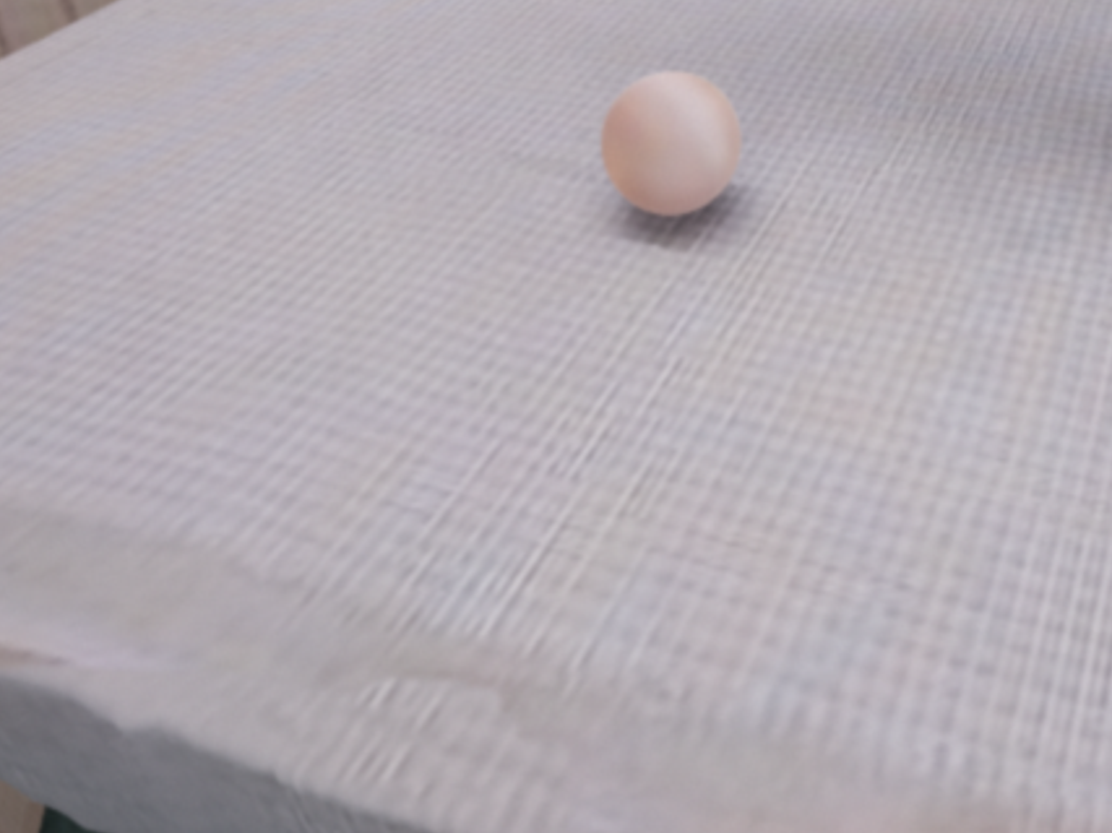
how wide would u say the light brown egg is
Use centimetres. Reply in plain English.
Side to side, the width of the light brown egg is about 6.1 cm.
